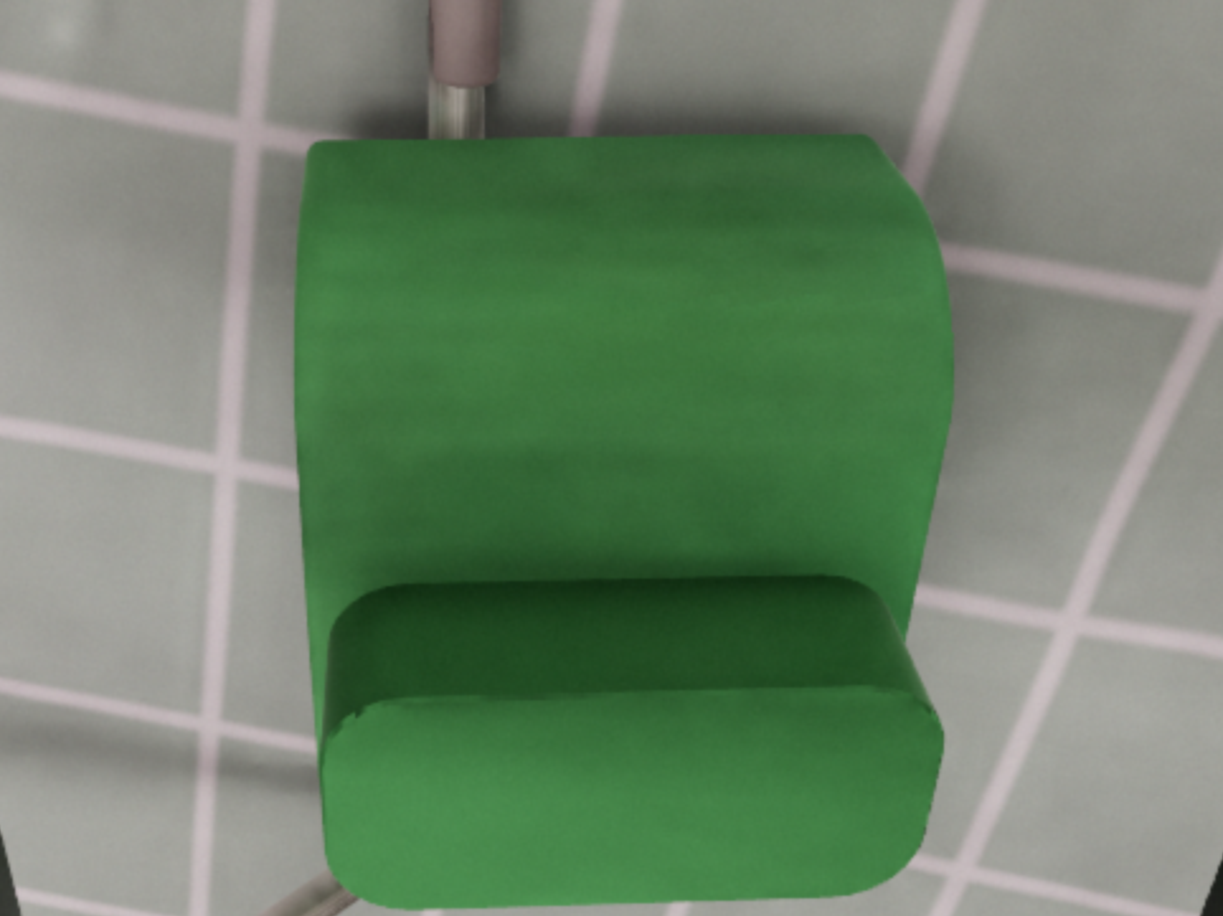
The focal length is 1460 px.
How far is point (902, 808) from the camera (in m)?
0.143
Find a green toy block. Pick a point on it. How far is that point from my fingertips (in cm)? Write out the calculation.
Where the fingertips would meet: pixel (605, 838), depth: about 10.9 cm
Green toy block: pixel (511, 607), depth: about 14.5 cm
Forward = object depth - fingertip depth = 14.5 - 10.9 = 3.6 cm
Right of the fingertips: about -0.6 cm
Down from the fingertips: about -1.3 cm
Total distance = sqrt(forward^2 + right^2 + down^2) = sqrt(3.6^2 + (-0.6)^2 + (-1.3)^2) = 3.9 cm
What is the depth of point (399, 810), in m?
0.140
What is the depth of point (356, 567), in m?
0.147
